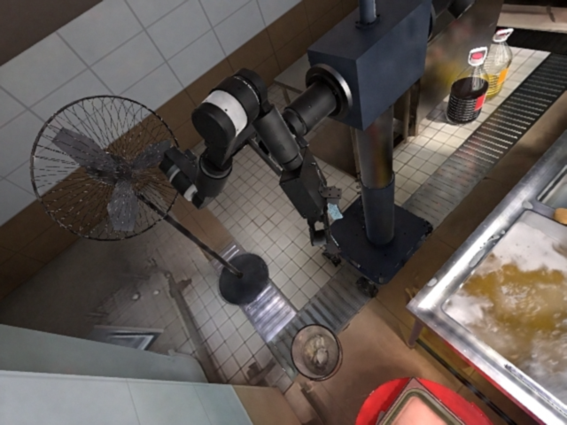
[request] What is the distance between the small waste bucket near (302, 335) and the standing fan near (252, 268), measured point to point? (Unit: meters)
[reply] 0.71
[request] Check: the standing fan near (252, 268) nearer than 1.6 metres to camera? (yes/no)
[reply] no
[request] Compute the depth of the small waste bucket near (302, 335) in camera coordinates. (Unit: meters)
[reply] 1.56
[request] which one closer to camera, the spot at pixel (415, 99) or the spot at pixel (500, 266)?
[reply] spot at pixel (500, 266)
[request] If I'm looking through this camera, how far away is the spot at pixel (393, 342)? (Unit: meters)
[reply] 1.60
[request] Find the distance between the spot at pixel (247, 244) and the camera. (Unit: meters)
[reply] 2.31
[request] farther from camera: the spot at pixel (343, 287) than the spot at pixel (399, 380)? (yes/no)
[reply] yes
[request] From where this photo was taken, how far away is the spot at pixel (469, 219)? (Unit: meters)
[reply] 1.85
